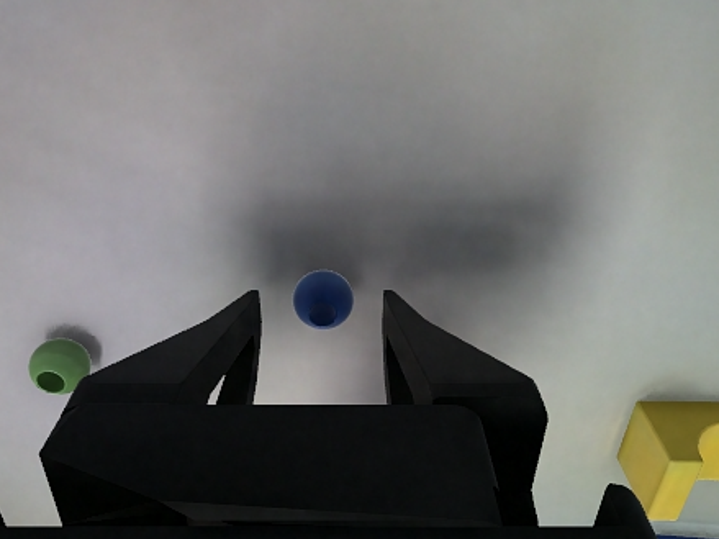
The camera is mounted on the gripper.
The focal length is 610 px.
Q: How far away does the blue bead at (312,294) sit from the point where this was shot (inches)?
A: 7
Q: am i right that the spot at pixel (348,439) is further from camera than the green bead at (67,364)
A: no
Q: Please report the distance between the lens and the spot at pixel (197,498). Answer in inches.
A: 4
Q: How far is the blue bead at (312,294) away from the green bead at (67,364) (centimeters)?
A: 8
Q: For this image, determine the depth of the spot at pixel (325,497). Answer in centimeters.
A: 9
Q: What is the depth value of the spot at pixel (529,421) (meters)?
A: 0.11
